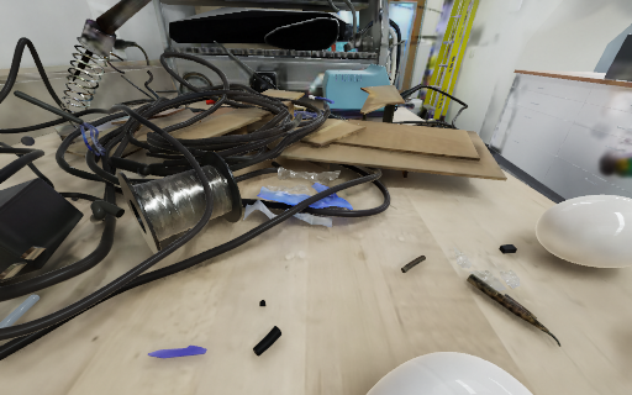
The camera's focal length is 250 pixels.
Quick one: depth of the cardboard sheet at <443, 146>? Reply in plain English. The cardboard sheet at <443, 146> appears at a camera distance of 26.2 centimetres.
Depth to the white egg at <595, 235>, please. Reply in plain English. From the viewpoint of this photo, the white egg at <595, 235> is 14.2 centimetres away.
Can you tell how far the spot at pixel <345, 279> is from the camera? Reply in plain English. The photo places the spot at pixel <345, 279> at a depth of 14.9 centimetres.
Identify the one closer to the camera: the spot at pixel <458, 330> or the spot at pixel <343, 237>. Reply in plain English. For the spot at pixel <458, 330> versus the spot at pixel <343, 237>, closer to the camera is the spot at pixel <458, 330>.
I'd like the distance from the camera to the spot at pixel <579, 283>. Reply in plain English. The estimated depth of the spot at pixel <579, 283> from the camera is 15.1 centimetres.
